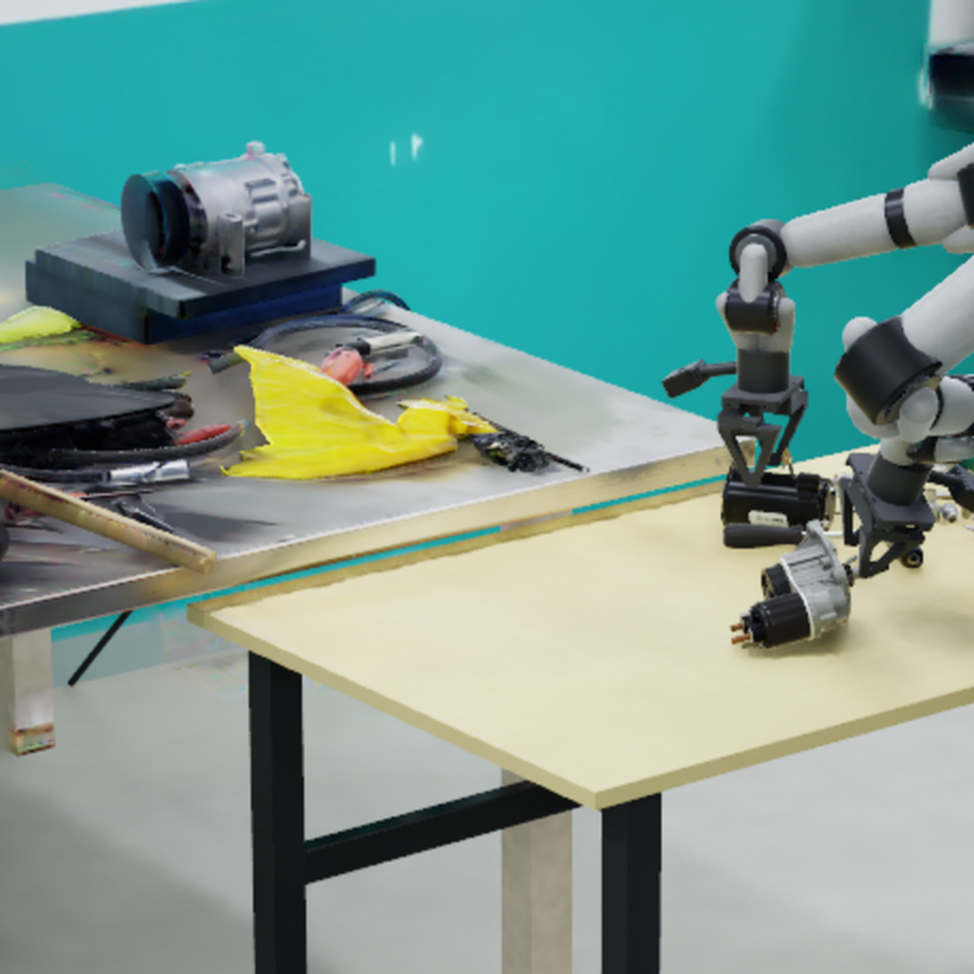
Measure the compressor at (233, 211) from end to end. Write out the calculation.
Physical span ≈ 22.9 cm
Edges: (125, 236), (310, 194)
Span in pixels = √((310 - 125)² + (236 - 194)²) = 190 px
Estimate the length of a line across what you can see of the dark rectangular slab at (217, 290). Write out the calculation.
Physical span ≈ 39.2 cm
Edges: (25, 282), (342, 296)
Span in pixels = √((342 - 25)² + (296 - 282)²) = 317 px
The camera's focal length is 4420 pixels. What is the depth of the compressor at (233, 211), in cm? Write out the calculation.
Depth = focal length · physical span / span in pixels = 4420 · 22.9 / 190 = 532.7 cm
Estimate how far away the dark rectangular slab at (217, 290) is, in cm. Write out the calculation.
Depth = focal length · physical span / span in pixels = 4420 · 39.2 / 317 = 546.6 cm
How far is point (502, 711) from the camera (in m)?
4.254
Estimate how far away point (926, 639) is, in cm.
446.7
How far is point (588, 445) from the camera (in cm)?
491.5
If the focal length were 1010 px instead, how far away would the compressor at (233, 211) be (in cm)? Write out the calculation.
Depth = focal length · physical span / span in pixels = 1010 · 22.9 / 190 = 121.7 cm
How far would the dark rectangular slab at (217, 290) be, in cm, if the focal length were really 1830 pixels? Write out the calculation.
Depth = focal length · physical span / span in pixels = 1830 · 39.2 / 317 = 226.3 cm
